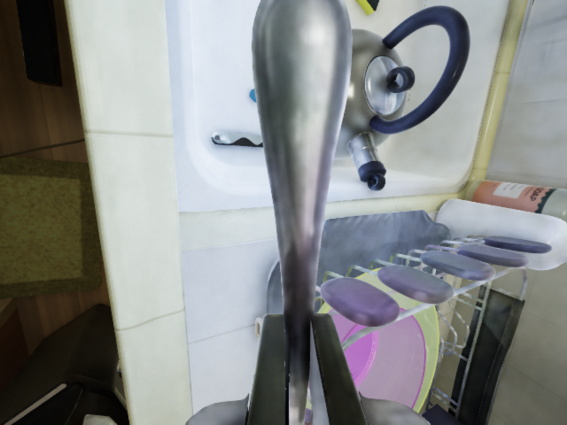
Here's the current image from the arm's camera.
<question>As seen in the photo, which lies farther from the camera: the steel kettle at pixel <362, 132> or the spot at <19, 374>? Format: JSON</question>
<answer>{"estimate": "spot at <19, 374>"}</answer>
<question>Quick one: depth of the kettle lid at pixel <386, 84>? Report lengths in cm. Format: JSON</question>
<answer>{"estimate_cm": 33.0}</answer>
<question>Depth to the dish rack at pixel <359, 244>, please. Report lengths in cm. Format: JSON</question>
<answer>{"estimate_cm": 30.6}</answer>
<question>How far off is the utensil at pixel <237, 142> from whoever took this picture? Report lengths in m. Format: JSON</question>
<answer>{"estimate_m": 0.391}</answer>
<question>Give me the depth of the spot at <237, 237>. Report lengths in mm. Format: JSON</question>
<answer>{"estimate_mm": 253}</answer>
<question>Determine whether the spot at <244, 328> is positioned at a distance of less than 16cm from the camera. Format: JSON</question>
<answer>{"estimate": false}</answer>
